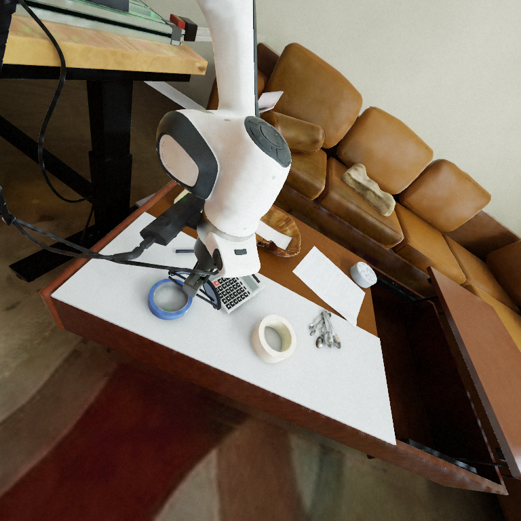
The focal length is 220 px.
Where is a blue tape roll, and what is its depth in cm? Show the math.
Location: (159, 313)
Edge pixels: (150, 289), (185, 313)
Apparent span = sqrt((185 - 150)^2 + (313 - 289)^2) = 42 px
Real span ≈ 9.1 cm
Depth = focal length * real span / apparent span = 220 * 9.1 / 42 = 47.7 cm
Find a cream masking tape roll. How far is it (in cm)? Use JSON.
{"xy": [280, 324], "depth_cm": 57.6}
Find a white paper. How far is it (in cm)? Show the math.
Location: (317, 262)
Edge pixels: (303, 258), (359, 310)
Apparent span = sqrt((359 - 303)^2 + (310 - 258)^2) = 76 px
Real span ≈ 28.2 cm
Depth = focal length * real span / apparent span = 220 * 28.2 / 76 = 81.6 cm
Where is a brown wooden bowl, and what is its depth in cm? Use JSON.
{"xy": [283, 226], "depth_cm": 86.7}
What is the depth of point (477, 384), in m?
0.658
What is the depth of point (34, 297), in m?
0.771
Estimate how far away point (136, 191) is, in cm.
124.3
